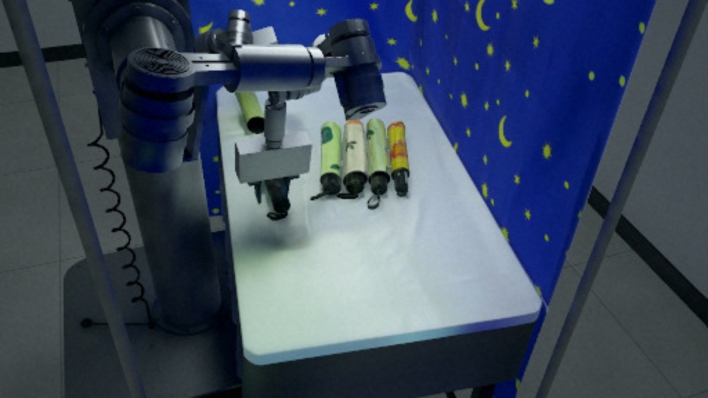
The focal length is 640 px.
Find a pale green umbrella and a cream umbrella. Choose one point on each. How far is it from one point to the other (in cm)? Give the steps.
Pale green umbrella: pixel (380, 178), depth ~ 151.4 cm
Cream umbrella: pixel (351, 188), depth ~ 150.6 cm
Difference in the image plane ~ 7.3 cm
Depth difference = 151.4 - 150.6 = 0.8 cm
Distance = sqrt(difference in the image plane**2 + depth difference**2) = sqrt(7.3**2 + 0.8**2) = 7.3 cm
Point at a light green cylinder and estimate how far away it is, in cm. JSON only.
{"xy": [332, 158], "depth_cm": 154.6}
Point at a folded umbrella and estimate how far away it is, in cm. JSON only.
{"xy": [329, 185], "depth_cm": 149.4}
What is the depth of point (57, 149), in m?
0.76
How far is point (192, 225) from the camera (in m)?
1.41
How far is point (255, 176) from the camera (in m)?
1.33
